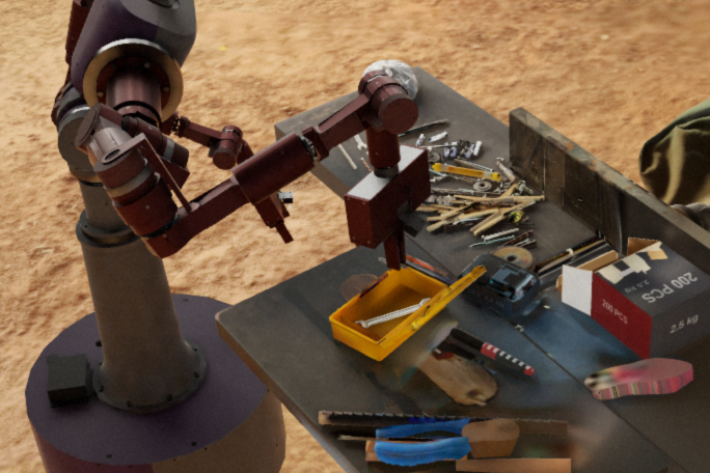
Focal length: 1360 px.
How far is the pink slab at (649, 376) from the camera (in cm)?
197.1
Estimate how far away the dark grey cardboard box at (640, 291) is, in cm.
211.3
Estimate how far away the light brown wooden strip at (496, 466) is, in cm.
186.9
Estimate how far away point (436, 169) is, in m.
2.479
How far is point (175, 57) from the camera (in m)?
2.406
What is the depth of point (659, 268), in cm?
207.7
